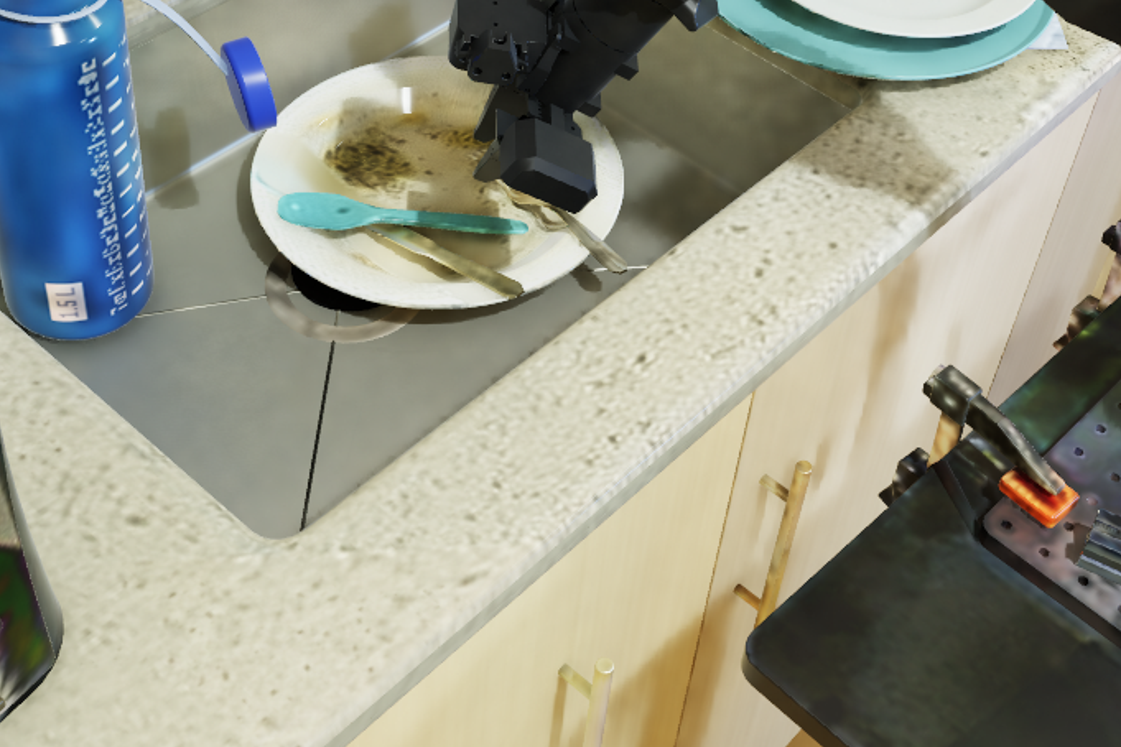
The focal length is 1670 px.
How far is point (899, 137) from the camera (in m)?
1.087
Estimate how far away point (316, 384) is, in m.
1.096
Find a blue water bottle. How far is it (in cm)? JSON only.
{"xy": [50, 46], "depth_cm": 94.0}
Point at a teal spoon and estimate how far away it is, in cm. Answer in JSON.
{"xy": [302, 213], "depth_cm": 117.2}
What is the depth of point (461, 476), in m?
0.850
